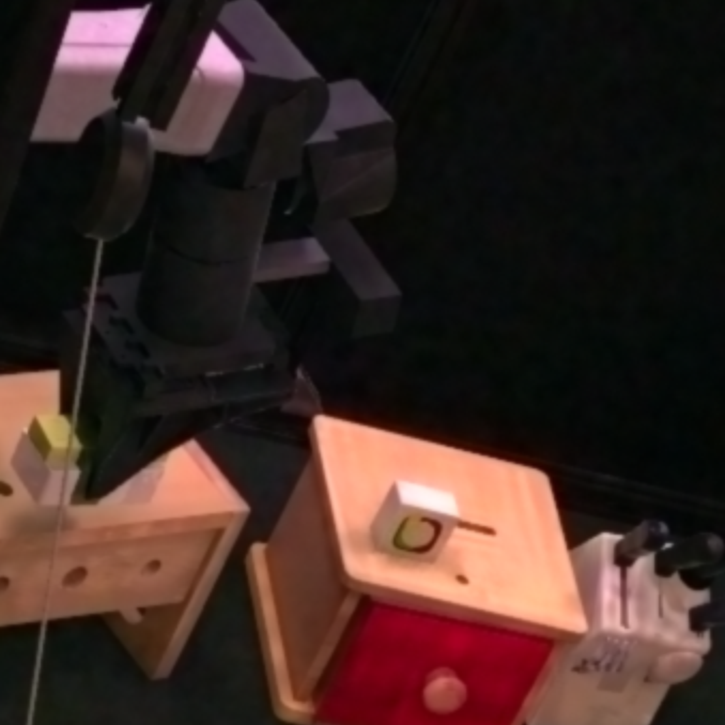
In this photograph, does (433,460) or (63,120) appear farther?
(433,460)

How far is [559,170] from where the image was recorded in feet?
9.88

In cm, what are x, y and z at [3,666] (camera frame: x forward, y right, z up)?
(278.5, -19.9, -16.8)

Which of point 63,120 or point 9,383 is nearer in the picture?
point 63,120

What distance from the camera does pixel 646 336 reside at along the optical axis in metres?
3.10

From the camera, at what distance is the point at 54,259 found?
9.815ft

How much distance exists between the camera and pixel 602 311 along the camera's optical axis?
3.08m

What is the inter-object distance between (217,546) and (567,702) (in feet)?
0.86

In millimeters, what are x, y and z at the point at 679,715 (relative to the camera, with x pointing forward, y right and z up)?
(3010, 189, -211)

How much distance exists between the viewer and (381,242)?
302.2 cm

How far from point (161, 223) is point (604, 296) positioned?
56.3cm

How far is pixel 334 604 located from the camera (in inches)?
110.97

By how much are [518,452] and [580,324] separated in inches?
4.19

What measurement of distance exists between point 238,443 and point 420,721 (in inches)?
10.89

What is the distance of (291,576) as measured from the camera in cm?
289.6

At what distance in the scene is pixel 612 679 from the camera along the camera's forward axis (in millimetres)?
2933
